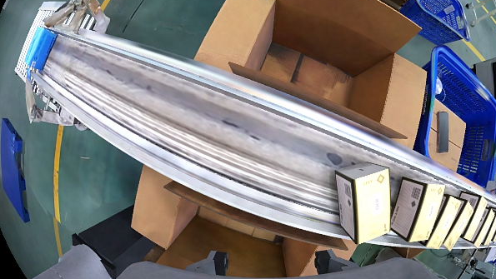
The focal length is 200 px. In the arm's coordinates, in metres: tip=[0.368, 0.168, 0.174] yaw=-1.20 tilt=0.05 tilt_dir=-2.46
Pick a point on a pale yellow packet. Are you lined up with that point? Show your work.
Pale yellow packet: pixel (367, 196)
Going straight down, the gripper lands at: (267, 196)
Offset right in the image ~ 0.148 m
Offset up in the image ~ 0.016 m
Image right, in the arm's axes = (cos(yaw), sin(yaw)) = (cos(-1.20), sin(-1.20)) = (0.362, -0.932)
Image up, in the arm's axes = (-sin(yaw), cos(yaw)) = (0.932, 0.362)
Move = offset right * image right + offset up * image up = 0.148 * (0.362, -0.932) + 0.016 * (0.932, 0.362) = (0.068, -0.132) m
Target = tip + move = (0.368, 0.168) + (0.068, -0.132) = (0.436, 0.036) m
Length of the move = sqrt(0.068**2 + (-0.132)**2) = 0.148 m
Lined up (within 0.02 m)? 0.148 >= 0.02, so no
